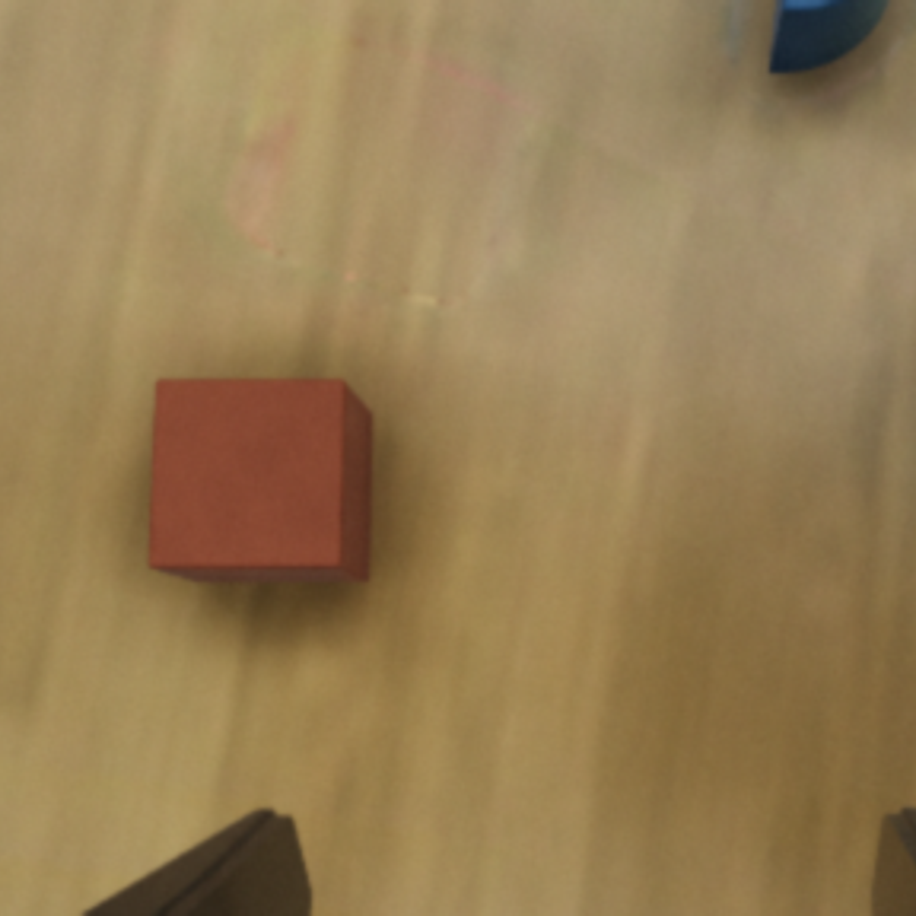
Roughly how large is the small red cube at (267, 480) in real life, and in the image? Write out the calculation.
Real span ≈ 3.2 cm
Opposite edges: (152, 480), (371, 480)
Apparent span = 371 − 152 = 219 px
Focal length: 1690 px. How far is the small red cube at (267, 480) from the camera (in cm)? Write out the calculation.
Depth = focal length × real span ÷ apparent span = 1690 × 3.2 ÷ 219 = 24.7 cm
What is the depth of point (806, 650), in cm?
24.9
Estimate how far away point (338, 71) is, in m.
0.262
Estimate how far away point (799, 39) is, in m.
0.249
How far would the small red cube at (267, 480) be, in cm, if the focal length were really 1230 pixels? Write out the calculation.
Depth = focal length × real span ÷ apparent span = 1230 × 3.2 ÷ 219 = 18.0 cm
